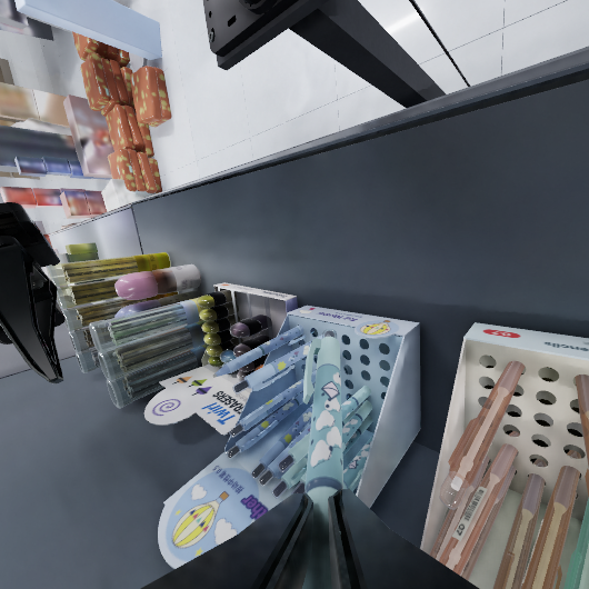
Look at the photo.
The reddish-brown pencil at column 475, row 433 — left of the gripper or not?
No
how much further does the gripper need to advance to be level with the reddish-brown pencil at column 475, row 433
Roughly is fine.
7cm
